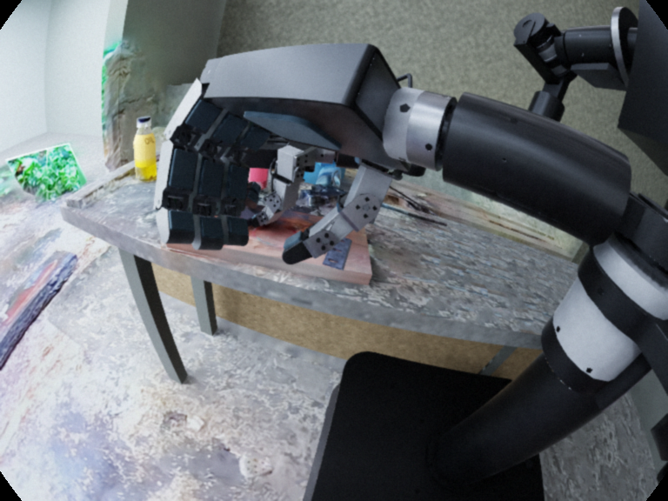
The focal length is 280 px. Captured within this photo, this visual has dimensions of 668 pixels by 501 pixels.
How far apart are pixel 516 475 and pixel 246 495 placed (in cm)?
79.3

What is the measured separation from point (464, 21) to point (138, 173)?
153.3cm

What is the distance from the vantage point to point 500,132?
0.094m

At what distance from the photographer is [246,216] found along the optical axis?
1.466 feet

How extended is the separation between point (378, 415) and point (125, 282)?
137.2cm

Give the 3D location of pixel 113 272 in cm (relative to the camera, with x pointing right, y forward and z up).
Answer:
(-122.9, 119.2, -12.4)

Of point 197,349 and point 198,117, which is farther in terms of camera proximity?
point 197,349

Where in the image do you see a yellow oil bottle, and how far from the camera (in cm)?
(143, 134), 49.9 cm

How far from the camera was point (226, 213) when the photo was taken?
0.806 feet

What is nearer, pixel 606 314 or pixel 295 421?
pixel 606 314

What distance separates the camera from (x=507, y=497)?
384 millimetres

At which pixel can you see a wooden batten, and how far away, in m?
(116,179), 0.518 m

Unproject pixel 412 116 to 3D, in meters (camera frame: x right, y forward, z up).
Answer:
(0.037, 0.117, 0.063)

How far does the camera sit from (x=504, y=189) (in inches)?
4.09

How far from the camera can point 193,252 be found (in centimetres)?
39.8

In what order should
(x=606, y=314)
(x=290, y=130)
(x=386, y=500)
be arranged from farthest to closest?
(x=386, y=500) > (x=290, y=130) > (x=606, y=314)

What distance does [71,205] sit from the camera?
1.343 feet

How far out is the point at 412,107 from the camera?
11.6 centimetres

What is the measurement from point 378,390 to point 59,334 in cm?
140.3
